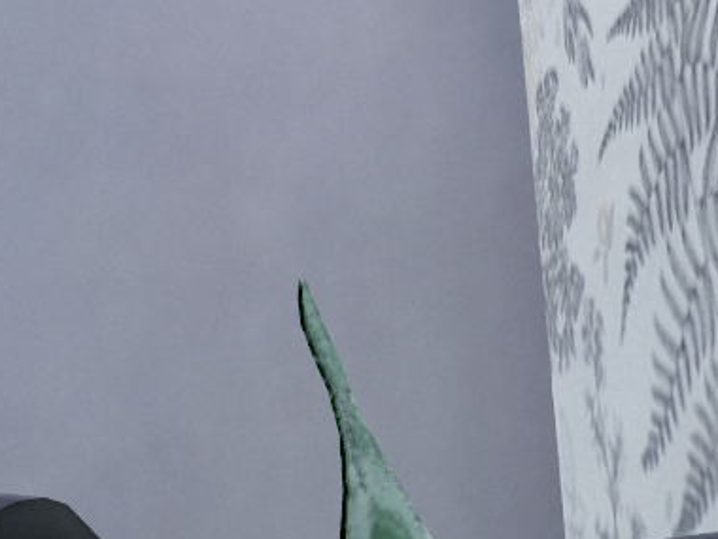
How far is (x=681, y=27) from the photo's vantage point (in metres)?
0.19

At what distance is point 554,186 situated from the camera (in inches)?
11.07

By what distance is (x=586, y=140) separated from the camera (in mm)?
252

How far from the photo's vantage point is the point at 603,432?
0.25 meters

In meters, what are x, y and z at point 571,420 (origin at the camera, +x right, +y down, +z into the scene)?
(0.057, 0.040, 0.274)

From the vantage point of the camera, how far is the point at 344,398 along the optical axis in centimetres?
8.4

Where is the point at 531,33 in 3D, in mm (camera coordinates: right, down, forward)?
(50, -68, 298)

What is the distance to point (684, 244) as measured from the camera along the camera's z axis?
196 mm

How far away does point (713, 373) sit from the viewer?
18.5 cm

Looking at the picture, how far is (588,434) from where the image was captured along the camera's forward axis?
10.21 inches

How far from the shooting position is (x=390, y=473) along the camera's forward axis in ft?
0.28

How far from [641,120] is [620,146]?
14 mm

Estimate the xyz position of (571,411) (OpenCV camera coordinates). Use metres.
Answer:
(0.057, 0.038, 0.273)
